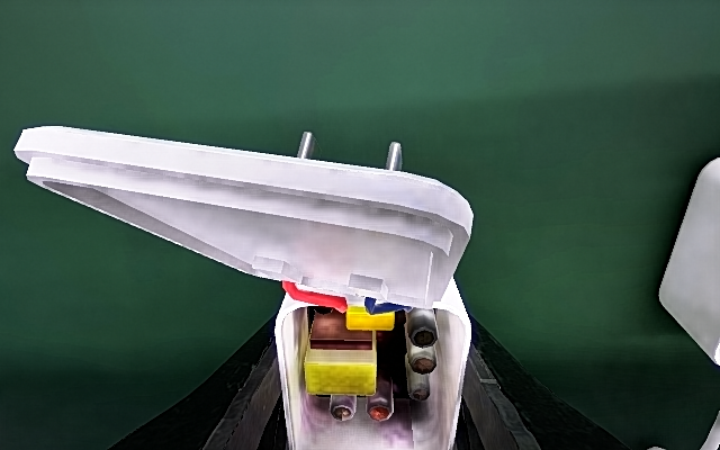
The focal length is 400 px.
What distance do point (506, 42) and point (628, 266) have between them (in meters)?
0.073

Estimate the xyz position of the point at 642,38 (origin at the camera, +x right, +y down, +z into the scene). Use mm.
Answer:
(62, -41, 89)

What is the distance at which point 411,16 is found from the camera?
0.292 ft

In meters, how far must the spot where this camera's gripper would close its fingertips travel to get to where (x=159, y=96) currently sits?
0.078

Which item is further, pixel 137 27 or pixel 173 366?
pixel 173 366

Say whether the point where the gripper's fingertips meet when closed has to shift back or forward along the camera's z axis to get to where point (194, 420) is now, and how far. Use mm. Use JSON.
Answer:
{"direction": "back", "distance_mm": 43}

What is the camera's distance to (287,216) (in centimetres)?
2.3

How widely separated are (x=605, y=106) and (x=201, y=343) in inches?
5.42

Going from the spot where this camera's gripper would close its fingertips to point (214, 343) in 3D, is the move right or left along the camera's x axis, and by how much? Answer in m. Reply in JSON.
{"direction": "left", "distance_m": 0.052}

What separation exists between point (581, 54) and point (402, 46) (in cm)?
4.0

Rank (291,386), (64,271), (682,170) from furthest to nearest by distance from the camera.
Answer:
(64,271)
(682,170)
(291,386)

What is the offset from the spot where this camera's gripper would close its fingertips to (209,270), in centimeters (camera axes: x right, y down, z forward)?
(-4.9, -1.2, 2.4)

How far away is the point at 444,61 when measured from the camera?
0.093m

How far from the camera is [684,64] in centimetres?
9.1

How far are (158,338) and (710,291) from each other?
159 millimetres

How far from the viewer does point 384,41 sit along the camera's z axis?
3.60 inches

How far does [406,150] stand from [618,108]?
0.051 m

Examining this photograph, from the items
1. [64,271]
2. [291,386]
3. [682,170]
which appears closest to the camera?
[291,386]

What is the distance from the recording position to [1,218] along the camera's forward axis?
0.385 ft

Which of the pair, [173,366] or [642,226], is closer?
[642,226]

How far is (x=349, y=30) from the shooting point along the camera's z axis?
91mm

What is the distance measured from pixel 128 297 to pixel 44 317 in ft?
0.107

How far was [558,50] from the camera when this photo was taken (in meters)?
0.091

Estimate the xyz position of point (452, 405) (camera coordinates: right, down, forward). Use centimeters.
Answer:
(1.8, 3.6, 7.9)

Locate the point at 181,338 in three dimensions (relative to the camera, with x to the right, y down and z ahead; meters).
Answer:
(-0.060, 0.038, 0.136)

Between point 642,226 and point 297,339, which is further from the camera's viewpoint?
point 642,226

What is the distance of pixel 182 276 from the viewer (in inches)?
4.89
